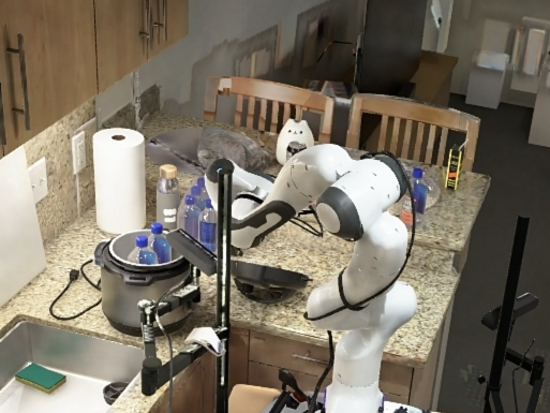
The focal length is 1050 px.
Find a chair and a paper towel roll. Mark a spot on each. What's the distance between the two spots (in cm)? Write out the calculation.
Chair: at (282, 91), depth: about 377.0 cm
Paper towel roll: at (125, 179), depth: about 308.3 cm
Difference in the image plane: about 54.6 cm
Depth difference = 377.0 - 308.3 = 68.7 cm
Straight-line distance = sqrt(difference in the image plane^2 + depth difference^2) = sqrt(54.6^2 + 68.7^2) = 87.8 cm
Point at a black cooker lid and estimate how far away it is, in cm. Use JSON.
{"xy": [252, 274], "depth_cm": 281.8}
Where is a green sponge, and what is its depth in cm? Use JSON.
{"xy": [54, 379], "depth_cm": 275.2}
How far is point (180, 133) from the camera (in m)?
3.550
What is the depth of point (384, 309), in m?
2.395
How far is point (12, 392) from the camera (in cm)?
271.7
